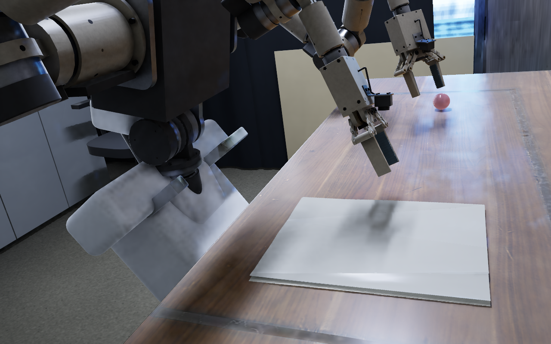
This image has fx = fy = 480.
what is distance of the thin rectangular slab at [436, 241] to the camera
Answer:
64.9 centimetres
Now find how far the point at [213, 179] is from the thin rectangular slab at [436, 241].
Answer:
68.7 centimetres
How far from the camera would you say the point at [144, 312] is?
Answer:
202.3 centimetres
